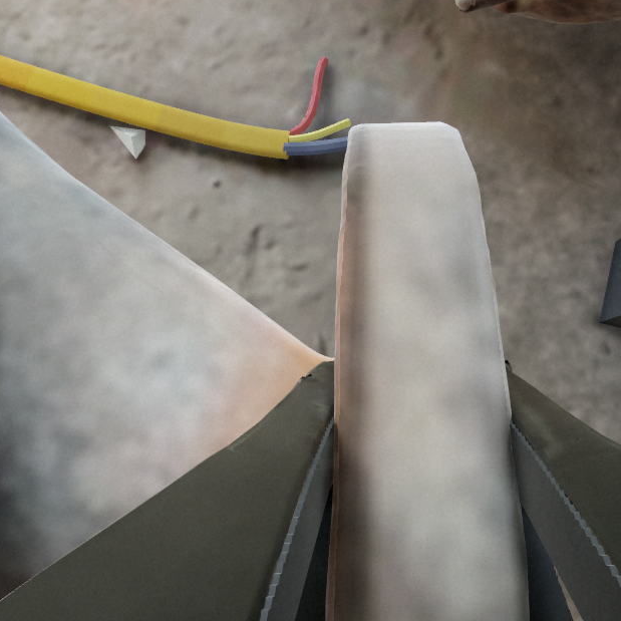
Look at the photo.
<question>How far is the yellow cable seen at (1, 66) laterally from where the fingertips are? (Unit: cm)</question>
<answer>About 20.8 cm to the left.</answer>
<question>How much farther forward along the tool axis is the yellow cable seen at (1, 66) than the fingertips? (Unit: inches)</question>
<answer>12.0 in forward.</answer>
